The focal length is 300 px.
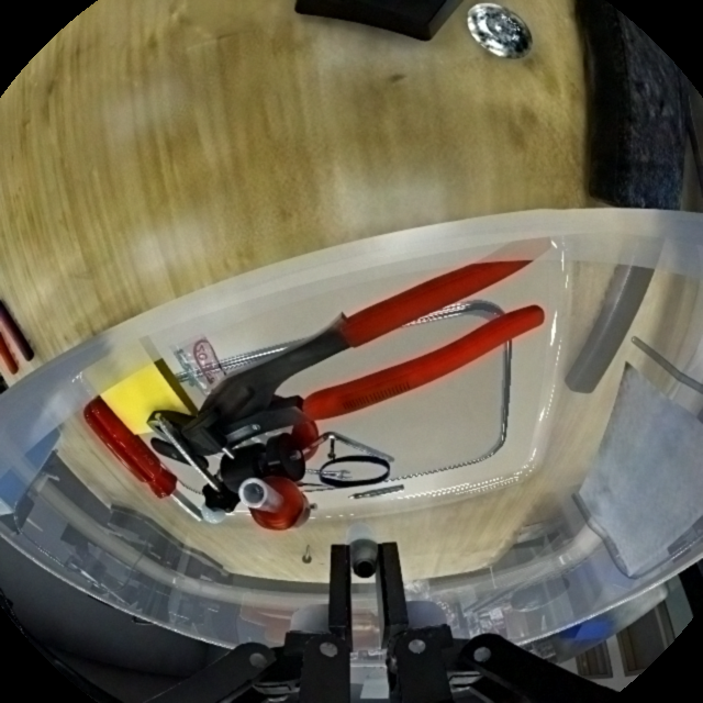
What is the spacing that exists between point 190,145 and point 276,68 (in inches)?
1.95

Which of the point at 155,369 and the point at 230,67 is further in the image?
the point at 155,369

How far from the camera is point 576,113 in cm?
7.8

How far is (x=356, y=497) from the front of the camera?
0.214m

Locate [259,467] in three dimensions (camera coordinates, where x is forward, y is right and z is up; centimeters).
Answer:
(15.8, -5.3, -6.7)

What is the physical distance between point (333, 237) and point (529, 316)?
0.314ft

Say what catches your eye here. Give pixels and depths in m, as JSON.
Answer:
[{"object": "rubber band", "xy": [361, 482], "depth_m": 0.203}, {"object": "red nut driver", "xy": [119, 434], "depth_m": 0.170}, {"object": "red-blue pliers", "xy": [17, 335], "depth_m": 0.140}]

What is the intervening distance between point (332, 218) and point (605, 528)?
0.220 meters

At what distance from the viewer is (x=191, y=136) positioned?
0.306ft

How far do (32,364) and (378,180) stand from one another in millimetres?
330

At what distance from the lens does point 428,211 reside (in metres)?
0.113

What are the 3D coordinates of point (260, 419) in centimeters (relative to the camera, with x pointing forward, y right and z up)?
(15.2, -4.8, -3.6)

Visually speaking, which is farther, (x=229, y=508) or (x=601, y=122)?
(x=229, y=508)

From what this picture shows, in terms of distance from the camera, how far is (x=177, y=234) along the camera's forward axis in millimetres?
118

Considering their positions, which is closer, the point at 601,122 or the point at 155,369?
the point at 601,122

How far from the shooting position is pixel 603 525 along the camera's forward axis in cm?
10.6

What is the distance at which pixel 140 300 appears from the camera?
5.35 inches

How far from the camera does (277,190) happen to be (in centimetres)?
10.9
